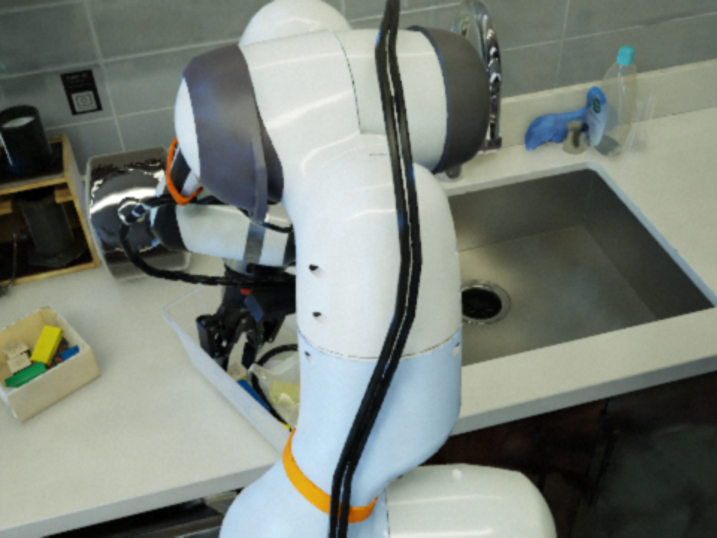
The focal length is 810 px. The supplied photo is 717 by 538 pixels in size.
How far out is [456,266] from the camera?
1.678 ft

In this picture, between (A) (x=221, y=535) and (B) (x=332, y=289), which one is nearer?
(B) (x=332, y=289)

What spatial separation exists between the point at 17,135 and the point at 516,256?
3.075 ft

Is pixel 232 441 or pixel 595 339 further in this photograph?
pixel 595 339

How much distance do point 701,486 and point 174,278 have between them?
1078mm

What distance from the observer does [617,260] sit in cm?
156.7

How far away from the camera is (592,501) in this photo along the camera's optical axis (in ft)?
4.43

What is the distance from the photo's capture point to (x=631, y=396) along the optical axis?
124.7cm

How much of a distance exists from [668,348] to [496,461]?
30.5 centimetres

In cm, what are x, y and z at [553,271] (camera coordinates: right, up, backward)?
(37.5, -0.4, -158.1)

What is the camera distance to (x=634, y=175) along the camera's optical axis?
4.995 ft

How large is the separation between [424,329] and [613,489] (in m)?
1.07

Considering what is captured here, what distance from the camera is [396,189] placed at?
43.8 cm

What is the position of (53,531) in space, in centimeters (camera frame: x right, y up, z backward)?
(-39.7, -34.1, -104.2)

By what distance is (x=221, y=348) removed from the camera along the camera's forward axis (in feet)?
3.60

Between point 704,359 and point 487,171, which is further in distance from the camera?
point 487,171

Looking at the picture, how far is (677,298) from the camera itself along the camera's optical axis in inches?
54.99
